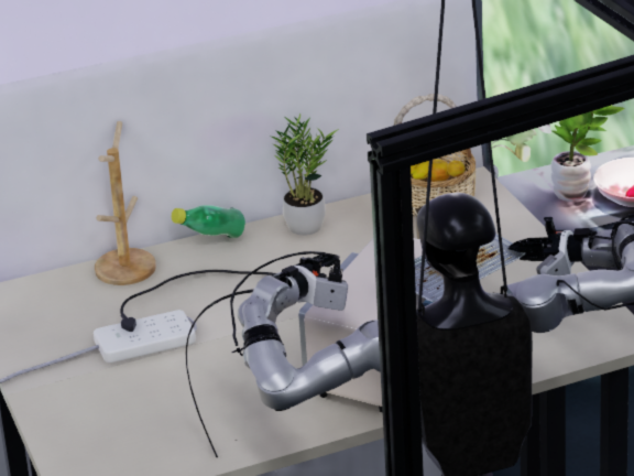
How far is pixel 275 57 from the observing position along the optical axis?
177.56 inches

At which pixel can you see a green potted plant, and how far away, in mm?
(310,208), 4575 mm

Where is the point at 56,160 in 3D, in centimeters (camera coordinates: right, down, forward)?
(-50.0, -14.9, 445.2)

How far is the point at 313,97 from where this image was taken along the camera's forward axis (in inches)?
180.43

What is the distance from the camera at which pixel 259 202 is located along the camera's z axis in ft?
15.281

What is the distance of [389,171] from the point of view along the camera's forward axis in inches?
109.77

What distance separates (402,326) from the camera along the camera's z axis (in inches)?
115.17

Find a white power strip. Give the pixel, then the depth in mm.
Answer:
(137,344), 4268 mm

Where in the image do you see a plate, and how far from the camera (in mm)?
(609, 174), 5544 mm

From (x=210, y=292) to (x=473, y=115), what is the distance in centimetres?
170.0

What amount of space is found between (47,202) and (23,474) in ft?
1.911

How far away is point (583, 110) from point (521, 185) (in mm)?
2699

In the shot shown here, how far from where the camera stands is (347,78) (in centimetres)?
458.9

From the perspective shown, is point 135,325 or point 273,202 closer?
point 135,325

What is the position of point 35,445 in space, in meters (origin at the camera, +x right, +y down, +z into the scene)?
(-0.493, 0.364, 4.062)

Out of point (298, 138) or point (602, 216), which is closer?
point (298, 138)

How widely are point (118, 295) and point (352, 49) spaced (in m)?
0.669

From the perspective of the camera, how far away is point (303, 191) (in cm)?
459.2

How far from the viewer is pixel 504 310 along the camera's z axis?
3.794 meters

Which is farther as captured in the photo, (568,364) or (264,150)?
(264,150)

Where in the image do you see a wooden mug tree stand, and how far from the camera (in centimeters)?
(123, 266), 452.8 centimeters
